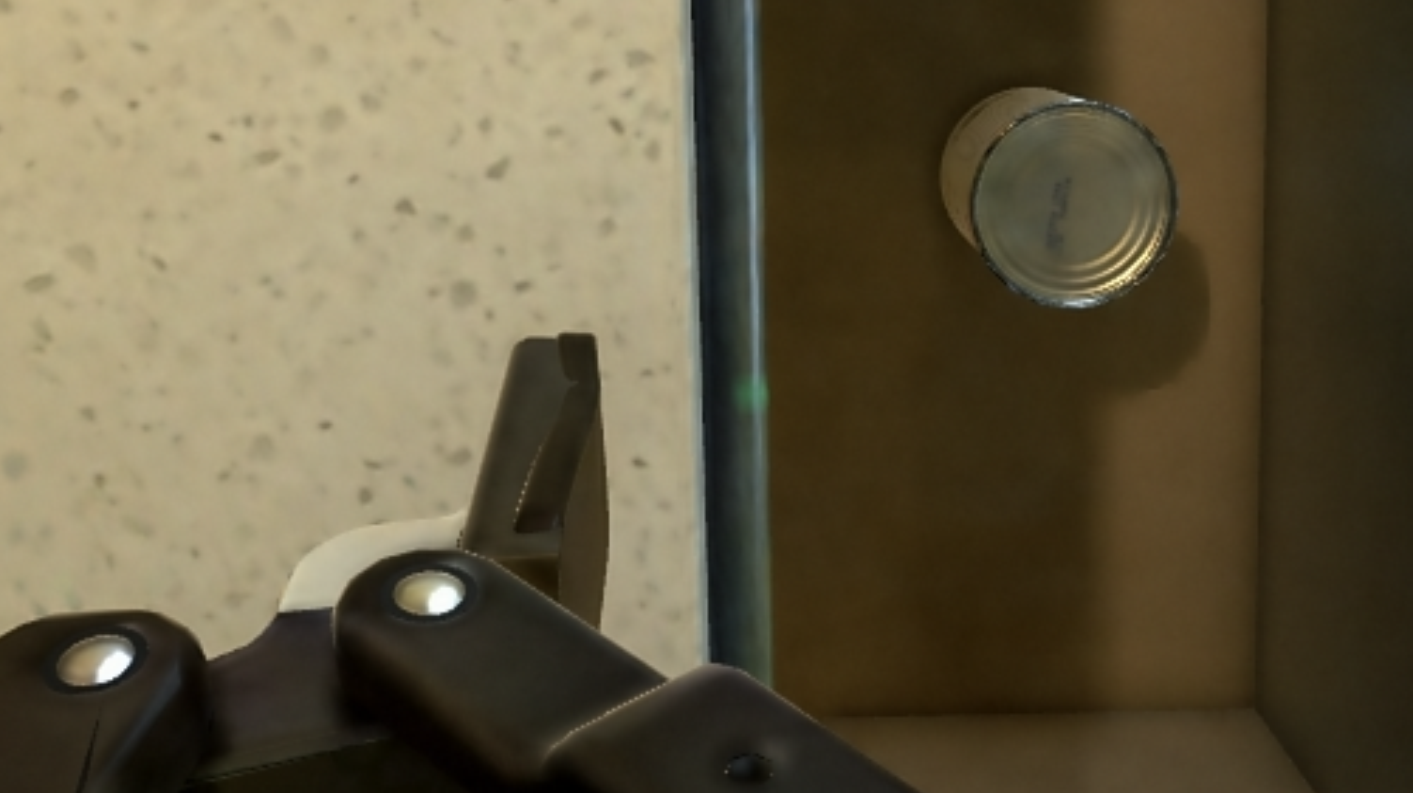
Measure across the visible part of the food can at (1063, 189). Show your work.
Real span ≈ 7.4 cm
Endpoints: (982, 255), (1144, 125)
Apparent span = √((1144 − 982)² + (255 − 125)²) = 208 px
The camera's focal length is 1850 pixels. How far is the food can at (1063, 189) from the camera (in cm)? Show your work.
Distance from the camera = focal length × real span ÷ apparent span = 1850 × 7.4 ÷ 208 = 65.8 cm
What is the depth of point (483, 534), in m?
0.12
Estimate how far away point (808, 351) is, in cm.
78.4
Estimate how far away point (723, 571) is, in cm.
36.6
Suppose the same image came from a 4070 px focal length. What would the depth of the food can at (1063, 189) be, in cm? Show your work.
Distance from the camera = focal length × real span ÷ apparent span = 4070 × 7.4 ÷ 208 = 144.8 cm
